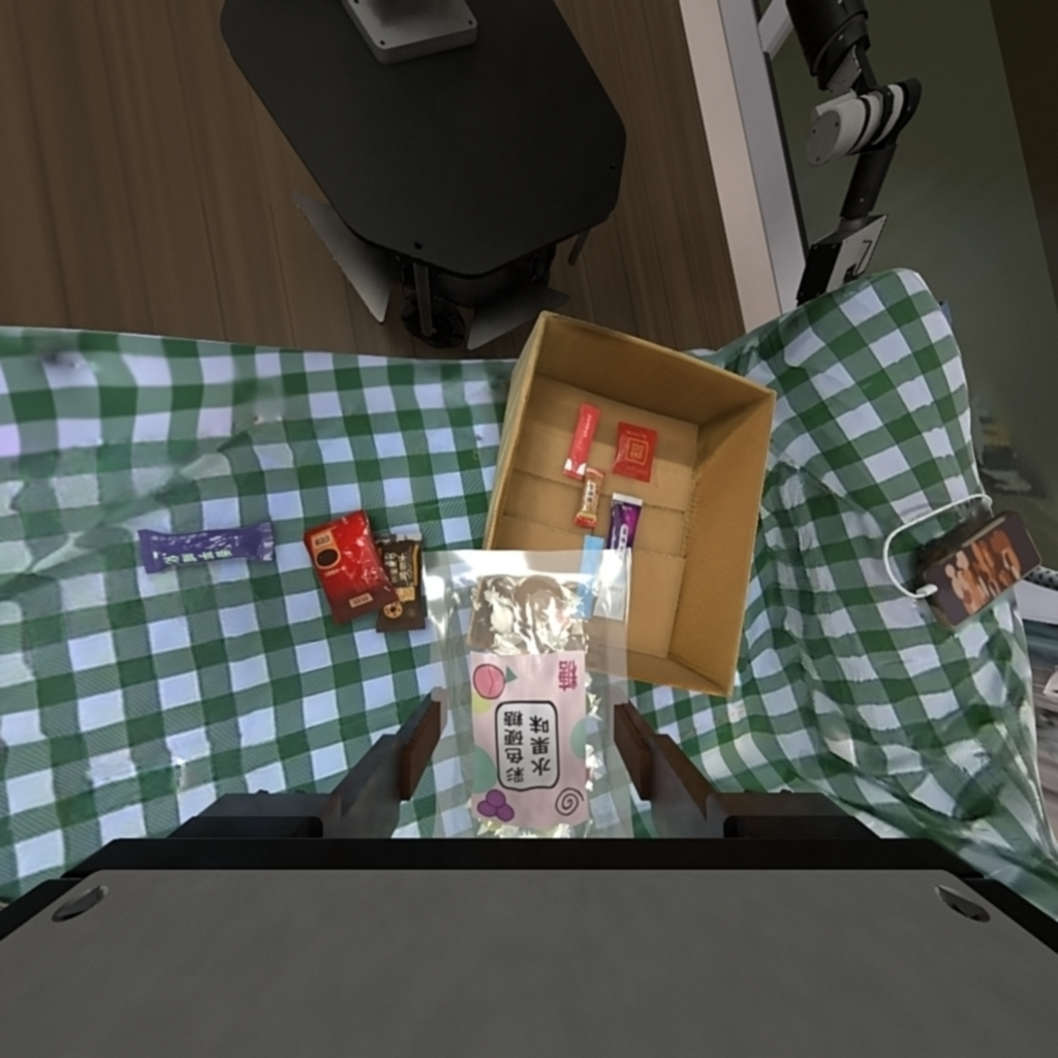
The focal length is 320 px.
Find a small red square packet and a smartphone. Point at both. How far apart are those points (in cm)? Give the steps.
Small red square packet: at (631, 459), depth ≈ 40.6 cm
Smartphone: at (986, 579), depth ≈ 35.2 cm
Offset in the image plane ≈ 40.0 cm
Depth offset = 40.6 - 35.2 = 5.4 cm
Straight-line distance = sqrt(offset in the image plane^2 + depth offset^2) = sqrt(40.0^2 + 5.4^2) = 40.4 cm
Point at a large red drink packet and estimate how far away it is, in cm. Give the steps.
Pixel: (343, 547)
Edges: (331, 521), (368, 612)
Size in the image = sqrt((368 - 331)^2 + (612 - 521)^2) = 98 px
Real size ≈ 10.6 cm
Distance from the camera = focal length * real size / size in the image = 320 * 10.6 / 98 = 34.6 cm
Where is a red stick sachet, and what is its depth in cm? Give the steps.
Pixel: (588, 415)
Edges: (572, 477), (591, 406)
Size in the image = sqrt((591 - 572)^2 + (477 - 406)^2) = 73 px
Real size ≈ 9.6 cm
Distance from the camera = focal length * real size / size in the image = 320 * 9.6 / 73 = 42.1 cm
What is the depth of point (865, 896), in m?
0.045
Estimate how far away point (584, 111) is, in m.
0.540
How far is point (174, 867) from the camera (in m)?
0.049
